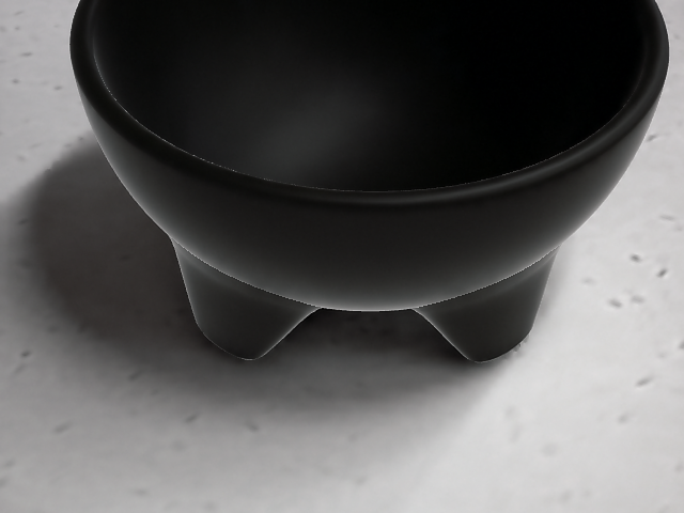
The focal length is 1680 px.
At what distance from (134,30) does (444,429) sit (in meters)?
0.110

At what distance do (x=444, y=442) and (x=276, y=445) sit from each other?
0.111ft

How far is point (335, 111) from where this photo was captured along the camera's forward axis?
0.398 metres

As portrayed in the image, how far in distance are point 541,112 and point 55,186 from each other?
11.7cm

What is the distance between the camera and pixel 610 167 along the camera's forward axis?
318mm

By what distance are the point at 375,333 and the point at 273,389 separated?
0.028 meters

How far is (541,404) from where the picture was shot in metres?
0.347

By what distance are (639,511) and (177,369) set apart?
10.0 cm

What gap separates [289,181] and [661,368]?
0.312 ft

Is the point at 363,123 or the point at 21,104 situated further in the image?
the point at 21,104

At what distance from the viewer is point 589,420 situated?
343mm

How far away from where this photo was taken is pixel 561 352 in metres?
0.359

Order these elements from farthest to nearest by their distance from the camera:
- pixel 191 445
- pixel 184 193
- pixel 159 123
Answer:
pixel 159 123 → pixel 191 445 → pixel 184 193

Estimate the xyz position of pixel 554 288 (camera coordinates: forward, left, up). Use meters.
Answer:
(0.375, -0.047, -0.007)

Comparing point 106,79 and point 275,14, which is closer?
point 106,79

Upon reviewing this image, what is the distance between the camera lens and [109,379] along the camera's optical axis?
0.351 meters

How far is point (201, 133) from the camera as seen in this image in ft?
1.247

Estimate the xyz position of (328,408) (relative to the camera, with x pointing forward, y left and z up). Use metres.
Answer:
(0.345, 0.003, -0.031)

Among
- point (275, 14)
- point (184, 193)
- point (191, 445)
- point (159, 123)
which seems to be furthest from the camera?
point (275, 14)

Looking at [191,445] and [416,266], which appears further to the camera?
[191,445]

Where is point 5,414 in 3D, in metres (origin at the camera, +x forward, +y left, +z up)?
(0.343, 0.069, -0.032)

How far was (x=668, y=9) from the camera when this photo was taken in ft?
1.526

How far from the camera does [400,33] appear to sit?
39.8cm
